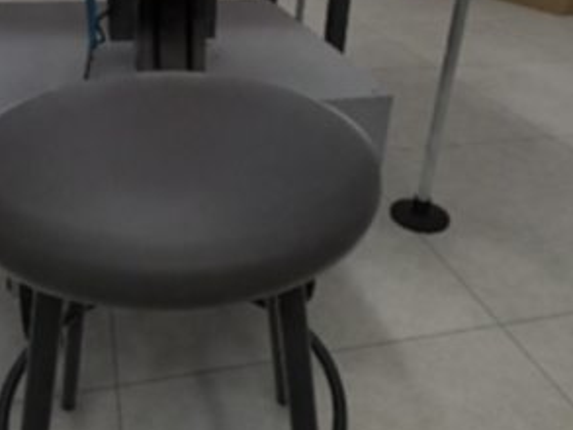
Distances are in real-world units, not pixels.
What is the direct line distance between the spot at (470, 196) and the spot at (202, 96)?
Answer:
Somewhere around 97.3cm.
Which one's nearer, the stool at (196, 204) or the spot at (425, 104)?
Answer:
I'd say the stool at (196, 204).
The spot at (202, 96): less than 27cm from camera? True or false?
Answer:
false
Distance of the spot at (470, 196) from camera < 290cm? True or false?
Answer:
true
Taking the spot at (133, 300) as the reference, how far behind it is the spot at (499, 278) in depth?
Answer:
Around 78.2cm deeper.
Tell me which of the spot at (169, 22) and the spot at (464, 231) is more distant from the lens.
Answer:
The spot at (464, 231) is deeper.
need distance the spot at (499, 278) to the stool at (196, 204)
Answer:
Approximately 87.2cm.
